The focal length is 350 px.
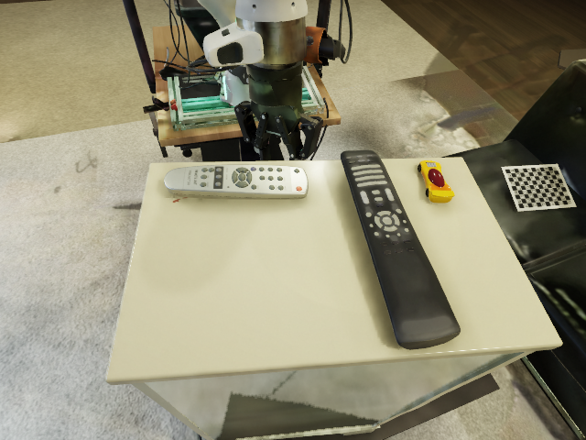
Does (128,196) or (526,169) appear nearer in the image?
(526,169)

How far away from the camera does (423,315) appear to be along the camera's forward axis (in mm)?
318

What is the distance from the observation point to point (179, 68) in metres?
1.33

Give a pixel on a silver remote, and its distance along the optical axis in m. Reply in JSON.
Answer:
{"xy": [219, 183], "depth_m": 0.399}

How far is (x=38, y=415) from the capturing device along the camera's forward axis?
123.0 cm

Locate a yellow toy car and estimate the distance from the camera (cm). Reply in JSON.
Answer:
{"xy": [442, 191], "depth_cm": 42.3}

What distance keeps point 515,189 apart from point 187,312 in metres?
1.53

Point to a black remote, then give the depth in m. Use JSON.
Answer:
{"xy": [375, 191], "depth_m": 0.397}

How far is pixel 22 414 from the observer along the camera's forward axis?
1228 mm

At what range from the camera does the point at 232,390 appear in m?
0.38

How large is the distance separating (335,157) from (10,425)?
189.7 centimetres

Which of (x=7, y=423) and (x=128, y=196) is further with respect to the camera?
(x=128, y=196)

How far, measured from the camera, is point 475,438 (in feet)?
4.19

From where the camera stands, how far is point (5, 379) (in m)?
1.29

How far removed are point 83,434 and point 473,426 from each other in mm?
1396

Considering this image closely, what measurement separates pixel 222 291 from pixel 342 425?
603mm

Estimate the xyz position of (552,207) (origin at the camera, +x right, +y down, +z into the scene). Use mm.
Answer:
(1068, -51, 1439)

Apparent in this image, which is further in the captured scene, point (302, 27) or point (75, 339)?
point (75, 339)

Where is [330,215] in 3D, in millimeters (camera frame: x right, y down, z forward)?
(44, -5, 409)

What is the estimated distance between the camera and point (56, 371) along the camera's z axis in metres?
1.32
